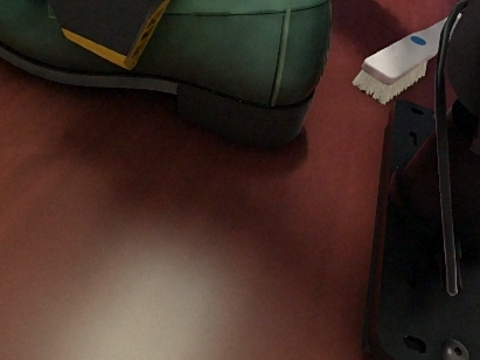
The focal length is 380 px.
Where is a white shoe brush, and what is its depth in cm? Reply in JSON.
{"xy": [387, 64], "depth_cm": 32.4}
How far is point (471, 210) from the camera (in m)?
0.18
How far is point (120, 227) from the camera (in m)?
0.20
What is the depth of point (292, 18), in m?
0.20
